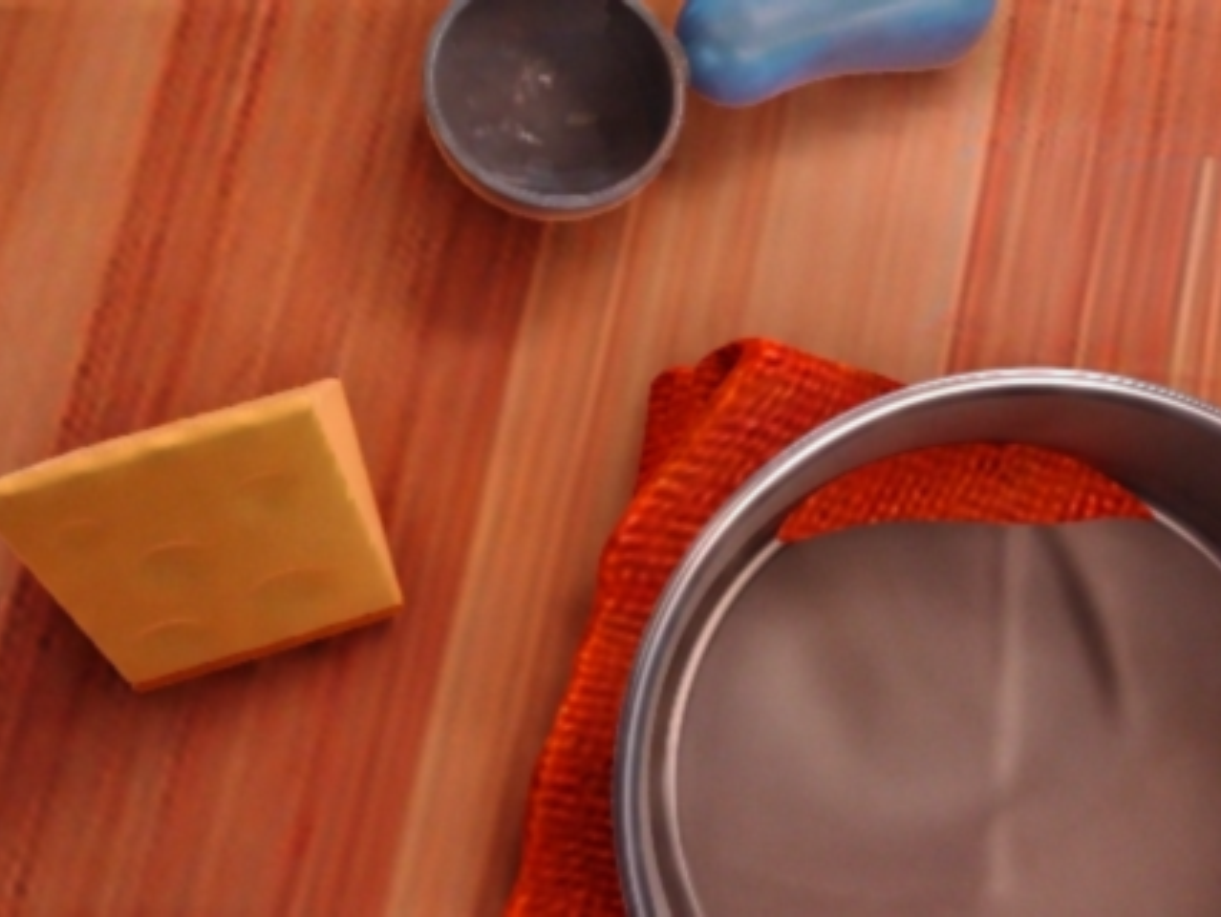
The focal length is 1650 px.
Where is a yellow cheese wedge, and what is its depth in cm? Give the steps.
Pixel: (213, 545)
Opposite edges: (45, 588), (372, 495)
Size in pixels = √((372 - 45)² + (588 - 495)²) = 340 px
True size ≈ 4.1 cm
Depth = focal length · true size / size in pixels = 1650 · 4.1 / 340 = 19.9 cm
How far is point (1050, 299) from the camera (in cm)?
23.7
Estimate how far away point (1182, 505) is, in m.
0.217
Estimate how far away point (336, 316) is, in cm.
23.8
